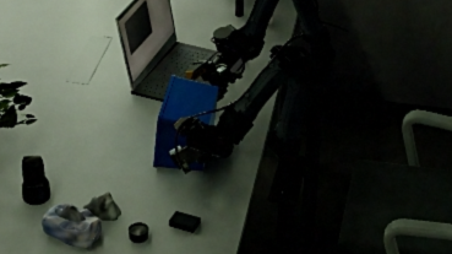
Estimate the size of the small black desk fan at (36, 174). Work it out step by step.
True size ≈ 14.5 cm
Edges: (36, 154), (36, 204)
Apparent size = 204 - 154 = 50 px
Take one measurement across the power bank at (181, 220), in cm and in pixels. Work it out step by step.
True size ≈ 8.2 cm
Edges: (170, 217), (198, 225)
Apparent size = sqrt((198 - 170)^2 + (225 - 217)^2) = 29 px
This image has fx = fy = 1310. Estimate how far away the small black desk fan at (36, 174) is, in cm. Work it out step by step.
Distance from the camera = focal length * true size / apparent size = 1310 * 14.5 / 50 = 379.9 cm
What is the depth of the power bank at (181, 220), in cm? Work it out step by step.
Distance from the camera = focal length * true size / apparent size = 1310 * 8.2 / 29 = 370.4 cm
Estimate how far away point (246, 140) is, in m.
3.920
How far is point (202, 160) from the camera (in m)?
3.658
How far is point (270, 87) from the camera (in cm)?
350.7
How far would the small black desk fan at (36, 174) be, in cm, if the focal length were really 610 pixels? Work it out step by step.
Distance from the camera = focal length * true size / apparent size = 610 * 14.5 / 50 = 176.9 cm
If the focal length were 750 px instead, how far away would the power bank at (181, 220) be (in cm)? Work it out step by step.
Distance from the camera = focal length * true size / apparent size = 750 * 8.2 / 29 = 212.1 cm
